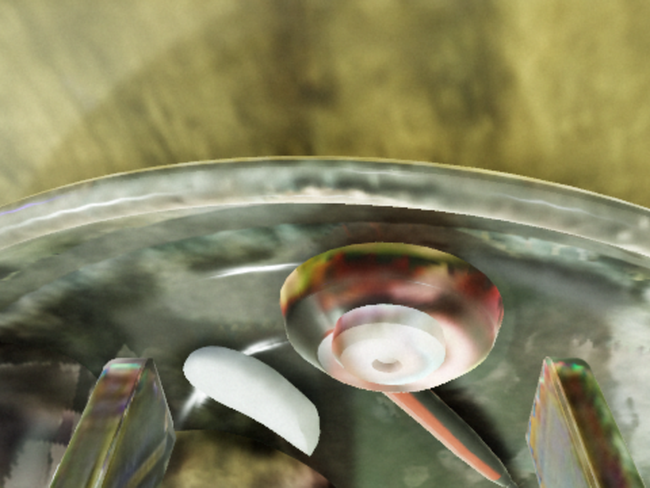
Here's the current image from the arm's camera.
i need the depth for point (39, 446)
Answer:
14.7 cm.
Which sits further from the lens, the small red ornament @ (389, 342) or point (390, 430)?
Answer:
Point (390, 430).
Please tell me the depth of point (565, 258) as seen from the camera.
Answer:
12.1 cm.
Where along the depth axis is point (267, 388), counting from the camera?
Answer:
16.1 cm.
